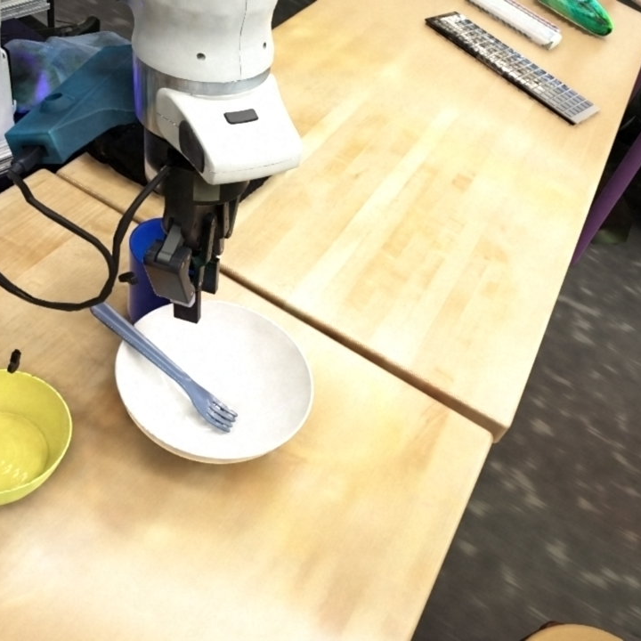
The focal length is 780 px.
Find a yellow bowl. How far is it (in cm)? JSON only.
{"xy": [20, 431], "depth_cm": 66.3}
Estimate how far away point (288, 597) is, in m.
0.651
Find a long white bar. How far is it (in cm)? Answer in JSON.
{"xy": [509, 10], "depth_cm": 162.7}
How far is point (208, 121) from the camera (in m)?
0.467
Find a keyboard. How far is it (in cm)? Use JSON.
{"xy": [514, 68], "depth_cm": 146.5}
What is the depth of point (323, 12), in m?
1.397
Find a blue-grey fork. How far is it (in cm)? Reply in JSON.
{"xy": [109, 316], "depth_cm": 66.9}
